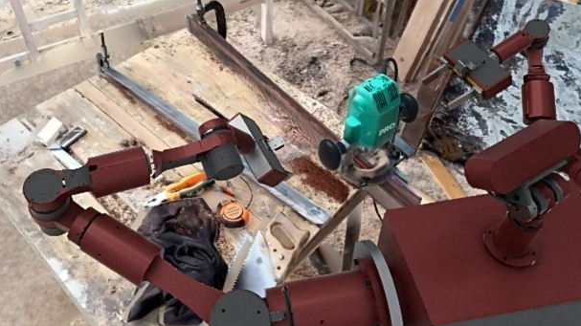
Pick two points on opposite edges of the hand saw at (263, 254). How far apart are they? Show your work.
Physical size ≈ 10.6 cm
Edge pixels: (250, 246), (287, 269)
Apparent size = sqrt((287 - 250)^2 + (269 - 246)^2) = 44 px
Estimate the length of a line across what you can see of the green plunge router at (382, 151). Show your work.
Physical size ≈ 26.3 cm
Edge pixels: (360, 189), (415, 97)
Apparent size = sqrt((415 - 360)^2 + (189 - 97)^2) = 107 px
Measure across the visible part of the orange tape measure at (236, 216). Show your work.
Physical size ≈ 6.9 cm
Edge pixels: (233, 200), (239, 228)
Apparent size = sqrt((239 - 233)^2 + (228 - 200)^2) = 29 px
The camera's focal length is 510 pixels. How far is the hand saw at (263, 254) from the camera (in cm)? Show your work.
Depth = focal length * physical size / apparent size = 510 * 10.6 / 44 = 122.9 cm
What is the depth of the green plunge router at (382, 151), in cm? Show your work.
Depth = focal length * physical size / apparent size = 510 * 26.3 / 107 = 125.4 cm
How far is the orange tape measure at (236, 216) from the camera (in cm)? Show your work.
Depth = focal length * physical size / apparent size = 510 * 6.9 / 29 = 121.3 cm
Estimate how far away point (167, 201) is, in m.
1.34
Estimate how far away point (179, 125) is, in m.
1.54
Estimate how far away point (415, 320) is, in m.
0.72
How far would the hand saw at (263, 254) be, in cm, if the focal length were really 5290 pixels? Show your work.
Depth = focal length * physical size / apparent size = 5290 * 10.6 / 44 = 1274.4 cm
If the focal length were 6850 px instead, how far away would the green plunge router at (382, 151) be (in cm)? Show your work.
Depth = focal length * physical size / apparent size = 6850 * 26.3 / 107 = 1683.7 cm
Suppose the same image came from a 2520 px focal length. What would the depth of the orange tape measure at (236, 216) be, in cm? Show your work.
Depth = focal length * physical size / apparent size = 2520 * 6.9 / 29 = 599.6 cm
